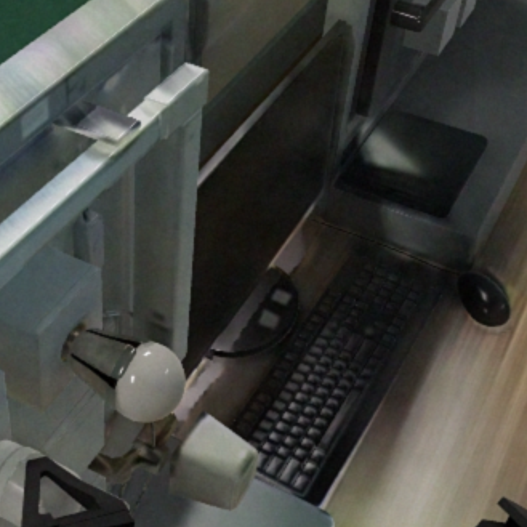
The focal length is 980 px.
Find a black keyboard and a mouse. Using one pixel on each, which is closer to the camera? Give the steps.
Black keyboard: pixel (303, 460), depth ≈ 122.8 cm
Mouse: pixel (474, 293), depth ≈ 143.8 cm
Depths: 122.8 < 143.8
Closer: black keyboard
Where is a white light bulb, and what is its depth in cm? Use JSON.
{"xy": [2, 478], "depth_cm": 63.6}
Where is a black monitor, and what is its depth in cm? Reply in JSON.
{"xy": [282, 141], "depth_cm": 128.2}
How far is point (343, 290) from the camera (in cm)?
145.9
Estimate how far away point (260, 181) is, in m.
1.256
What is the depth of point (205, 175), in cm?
108.9
